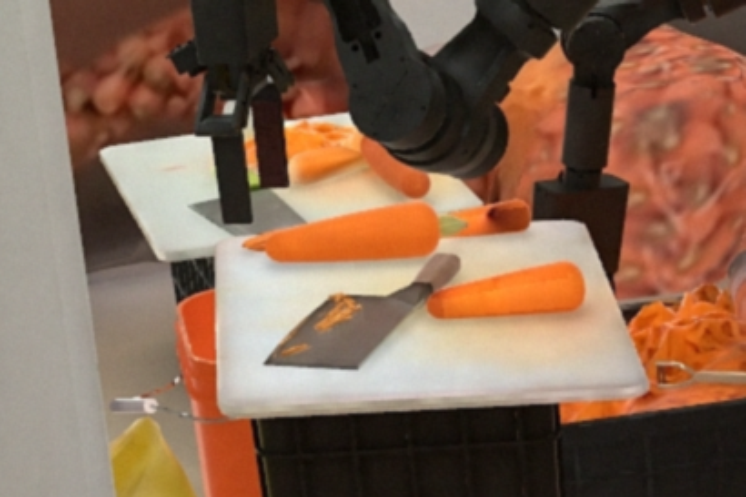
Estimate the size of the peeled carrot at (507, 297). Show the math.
Physical size ~ 13.9 cm
Edges: (429, 313), (583, 282)
Apparent size = sqrt((583 - 429)**2 + (313 - 282)**2) = 157 px
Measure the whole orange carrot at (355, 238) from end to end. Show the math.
Physical size ~ 19.1 cm
Edges: (265, 254), (465, 221)
Apparent size = sqrt((465 - 265)**2 + (254 - 221)**2) = 203 px
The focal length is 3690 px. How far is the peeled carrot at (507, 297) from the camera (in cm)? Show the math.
Depth = focal length * physical size / apparent size = 3690 * 13.9 / 157 = 326.7 cm
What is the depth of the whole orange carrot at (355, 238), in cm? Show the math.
Depth = focal length * physical size / apparent size = 3690 * 19.1 / 203 = 347.2 cm
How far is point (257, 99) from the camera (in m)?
2.873
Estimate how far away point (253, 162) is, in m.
4.266
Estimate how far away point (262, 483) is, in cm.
321.1
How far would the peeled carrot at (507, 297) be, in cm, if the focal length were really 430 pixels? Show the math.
Depth = focal length * physical size / apparent size = 430 * 13.9 / 157 = 38.1 cm
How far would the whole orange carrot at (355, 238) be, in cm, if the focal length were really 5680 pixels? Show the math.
Depth = focal length * physical size / apparent size = 5680 * 19.1 / 203 = 534.4 cm
